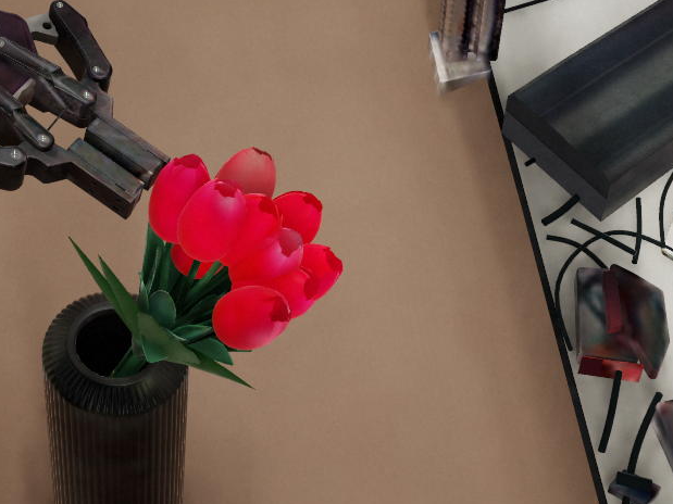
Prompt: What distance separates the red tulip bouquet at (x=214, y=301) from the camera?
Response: 3ft

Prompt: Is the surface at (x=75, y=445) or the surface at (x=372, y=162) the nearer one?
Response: The surface at (x=75, y=445)

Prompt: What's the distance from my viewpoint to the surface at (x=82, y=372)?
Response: 4ft

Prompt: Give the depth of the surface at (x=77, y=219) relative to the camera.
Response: 5ft

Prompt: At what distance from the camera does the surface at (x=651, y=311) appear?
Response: 4ft

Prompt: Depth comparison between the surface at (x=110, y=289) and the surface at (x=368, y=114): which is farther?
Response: The surface at (x=368, y=114)

